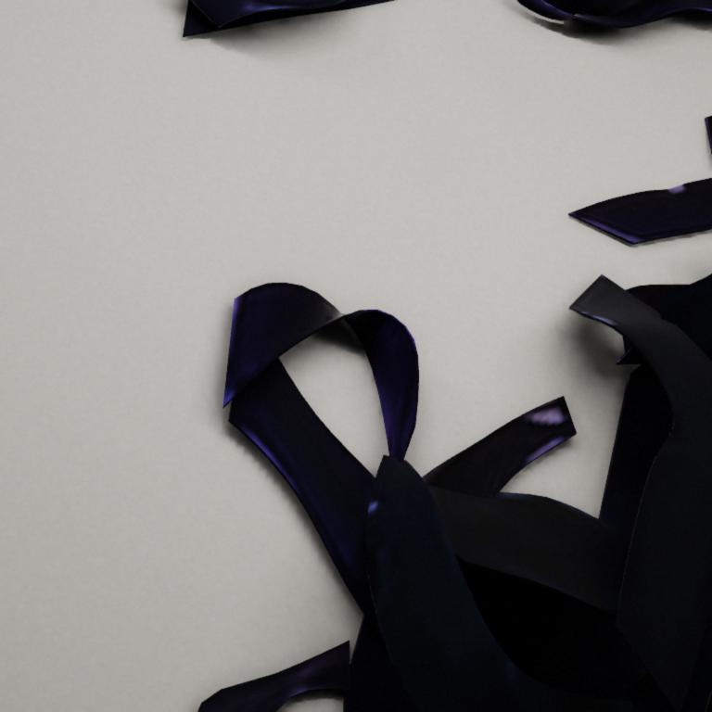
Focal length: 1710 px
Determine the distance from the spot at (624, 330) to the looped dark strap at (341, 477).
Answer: 17.7cm
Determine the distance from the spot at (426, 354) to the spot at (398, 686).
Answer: 20.2cm
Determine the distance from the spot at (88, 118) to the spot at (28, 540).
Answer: 26.8cm
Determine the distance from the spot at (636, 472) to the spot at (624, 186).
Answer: 22.1cm
